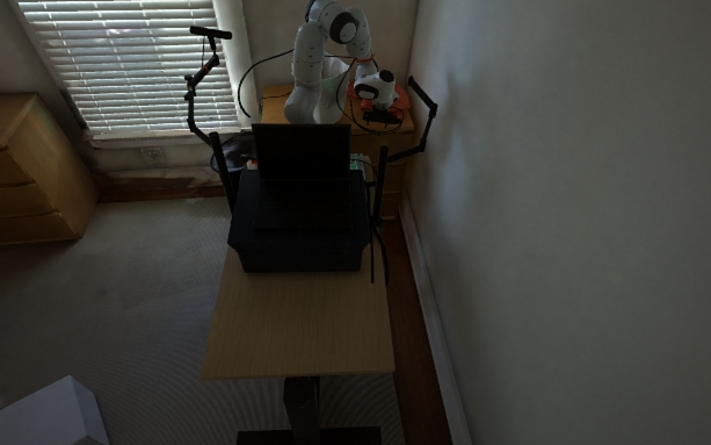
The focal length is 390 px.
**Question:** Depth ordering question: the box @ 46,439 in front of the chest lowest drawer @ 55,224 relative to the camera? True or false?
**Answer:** true

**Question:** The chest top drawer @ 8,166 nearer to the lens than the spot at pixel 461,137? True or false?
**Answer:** false

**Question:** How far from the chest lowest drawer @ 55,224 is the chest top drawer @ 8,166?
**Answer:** 0.45 m

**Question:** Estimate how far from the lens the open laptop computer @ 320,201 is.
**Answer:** 1.45 m

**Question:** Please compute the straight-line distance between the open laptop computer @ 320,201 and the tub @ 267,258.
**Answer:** 0.28 m

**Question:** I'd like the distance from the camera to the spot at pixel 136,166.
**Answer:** 2.63 m

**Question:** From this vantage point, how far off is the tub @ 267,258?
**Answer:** 1.40 m

